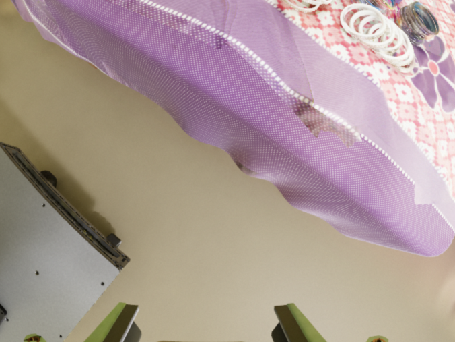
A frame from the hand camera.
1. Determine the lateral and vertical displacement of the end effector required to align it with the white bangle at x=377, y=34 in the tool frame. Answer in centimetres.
Right: 23.5 centimetres and up: 27.6 centimetres.
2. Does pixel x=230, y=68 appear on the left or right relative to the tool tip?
Right.
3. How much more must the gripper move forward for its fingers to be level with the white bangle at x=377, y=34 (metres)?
About 0.141 metres.
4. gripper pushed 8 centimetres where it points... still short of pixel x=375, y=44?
Yes.
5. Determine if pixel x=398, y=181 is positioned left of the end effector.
No.
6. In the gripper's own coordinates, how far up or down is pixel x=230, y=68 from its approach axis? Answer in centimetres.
Up: 20.5 centimetres.
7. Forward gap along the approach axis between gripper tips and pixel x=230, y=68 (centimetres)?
About 14.8 centimetres.
